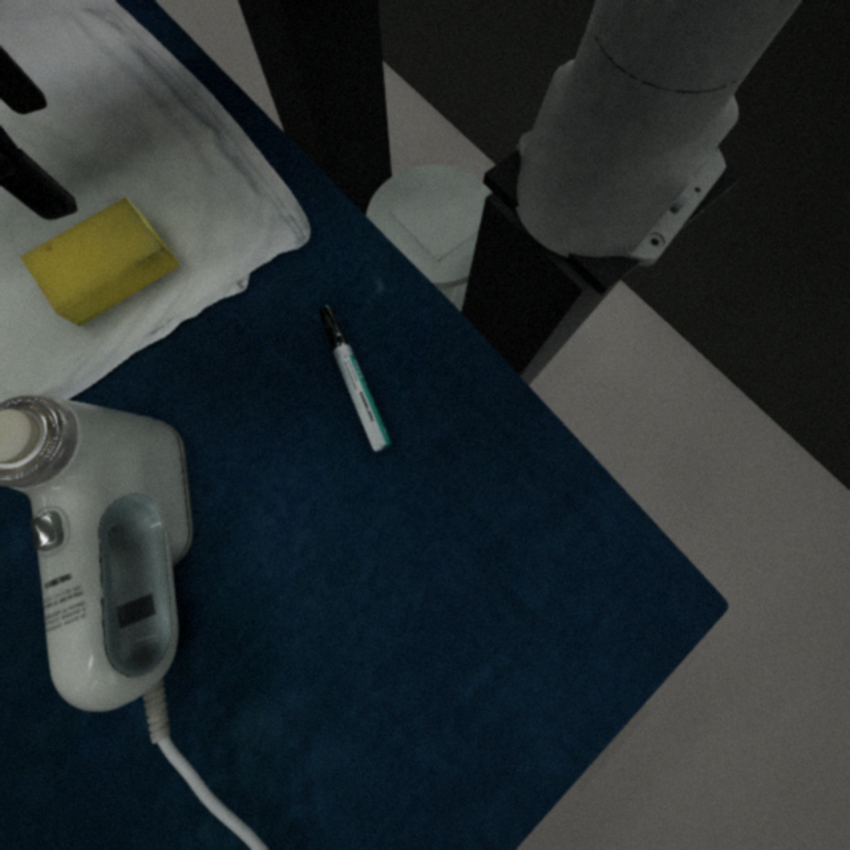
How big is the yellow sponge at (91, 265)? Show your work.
Real span ≈ 10.5 cm
Edge pixels: (45, 294), (153, 228)
Span in pixels = √((153 − 45)² + (294 − 228)²) = 127 px
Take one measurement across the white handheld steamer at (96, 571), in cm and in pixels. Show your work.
Real span ≈ 17.8 cm
Edge pixels: (96, 405), (96, 711)
Span in pixels = 711 − 405 = 306 px
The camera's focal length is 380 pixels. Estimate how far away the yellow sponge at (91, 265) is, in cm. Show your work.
Distance from the camera = focal length × real span ÷ span in pixels = 380 × 10.5 ÷ 127 = 31.4 cm
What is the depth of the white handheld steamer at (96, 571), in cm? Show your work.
Distance from the camera = focal length × real span ÷ span in pixels = 380 × 17.8 ÷ 306 = 22.1 cm
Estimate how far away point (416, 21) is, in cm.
141.7
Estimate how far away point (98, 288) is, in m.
0.325
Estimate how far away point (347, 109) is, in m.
0.608
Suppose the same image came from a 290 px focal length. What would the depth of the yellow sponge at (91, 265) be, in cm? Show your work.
Distance from the camera = focal length × real span ÷ span in pixels = 290 × 10.5 ÷ 127 = 24.0 cm
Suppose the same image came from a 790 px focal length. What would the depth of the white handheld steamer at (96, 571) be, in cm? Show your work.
Distance from the camera = focal length × real span ÷ span in pixels = 790 × 17.8 ÷ 306 = 46.0 cm
